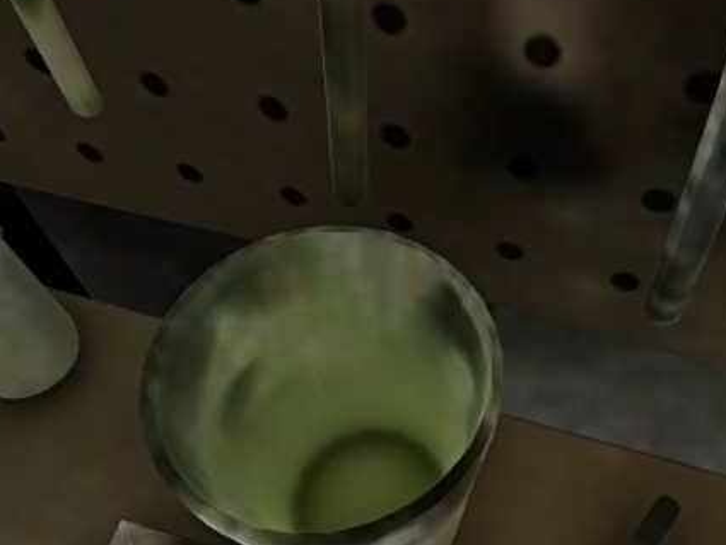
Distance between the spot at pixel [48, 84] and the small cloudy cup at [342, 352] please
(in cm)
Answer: 9.7 cm
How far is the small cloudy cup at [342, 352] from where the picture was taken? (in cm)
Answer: 10.8 cm
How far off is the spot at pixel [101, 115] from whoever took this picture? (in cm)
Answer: 16.3 cm
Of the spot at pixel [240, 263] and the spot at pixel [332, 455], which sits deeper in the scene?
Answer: the spot at pixel [332, 455]
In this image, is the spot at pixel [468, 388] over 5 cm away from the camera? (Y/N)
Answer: Y
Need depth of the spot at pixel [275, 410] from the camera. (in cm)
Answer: 10.9 cm
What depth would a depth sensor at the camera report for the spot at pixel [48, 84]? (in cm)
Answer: 16.1 cm
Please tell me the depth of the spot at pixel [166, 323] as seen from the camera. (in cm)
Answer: 8.2 cm
